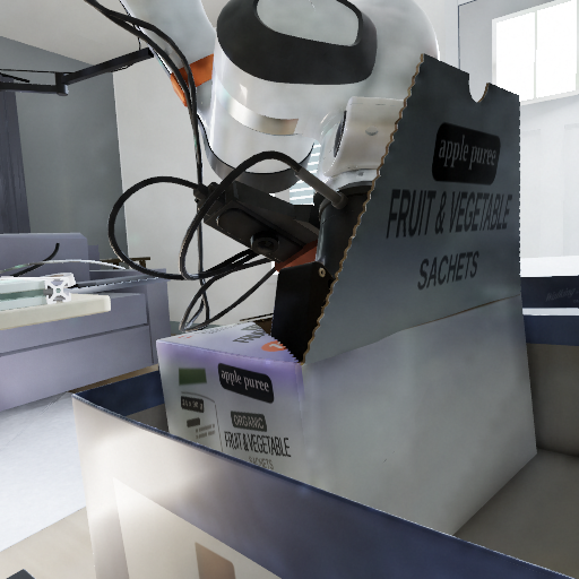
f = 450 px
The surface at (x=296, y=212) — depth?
~340 millimetres.

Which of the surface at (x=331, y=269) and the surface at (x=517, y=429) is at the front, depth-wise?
The surface at (x=331, y=269).

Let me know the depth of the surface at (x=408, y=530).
~102 millimetres.

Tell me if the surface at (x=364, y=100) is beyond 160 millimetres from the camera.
Yes.

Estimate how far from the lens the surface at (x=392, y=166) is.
~211 millimetres.

